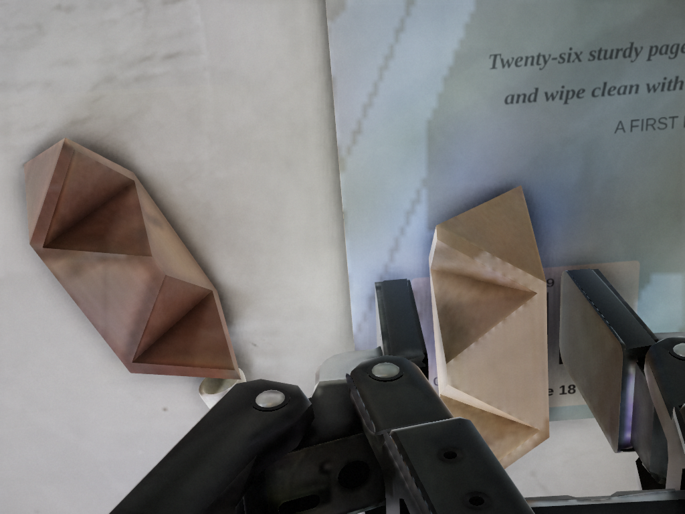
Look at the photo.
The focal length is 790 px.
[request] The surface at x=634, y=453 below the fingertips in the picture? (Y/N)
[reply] Y.
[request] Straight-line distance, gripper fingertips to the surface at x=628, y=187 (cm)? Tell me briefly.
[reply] Something like 4.1cm.
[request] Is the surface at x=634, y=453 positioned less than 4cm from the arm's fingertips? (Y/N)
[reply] N.
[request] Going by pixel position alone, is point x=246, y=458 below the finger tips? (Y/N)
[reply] Y.
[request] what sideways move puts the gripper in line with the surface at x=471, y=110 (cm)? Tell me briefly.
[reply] Something like 0.4cm to the left.
